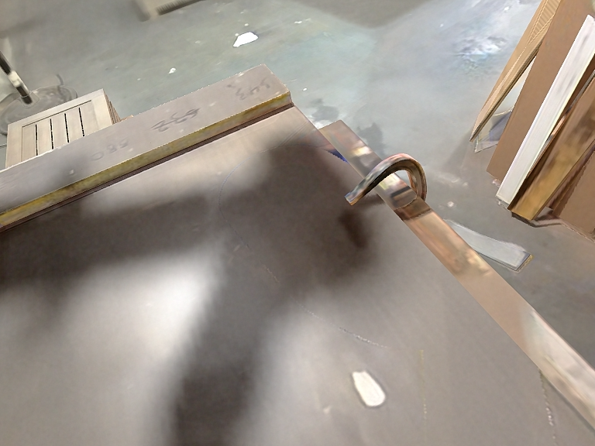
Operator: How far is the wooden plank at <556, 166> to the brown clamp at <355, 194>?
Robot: Approx. 42.1 inches
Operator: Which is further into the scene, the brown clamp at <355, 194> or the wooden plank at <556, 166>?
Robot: The wooden plank
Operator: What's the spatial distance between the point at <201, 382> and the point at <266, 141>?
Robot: Approx. 11.8 inches
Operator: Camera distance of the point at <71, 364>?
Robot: Approx. 15.1 inches
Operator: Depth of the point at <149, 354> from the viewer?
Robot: Approx. 14.8 inches
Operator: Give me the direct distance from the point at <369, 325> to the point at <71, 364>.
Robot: Approx. 10.2 inches
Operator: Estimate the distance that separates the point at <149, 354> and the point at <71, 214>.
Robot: Approx. 9.2 inches
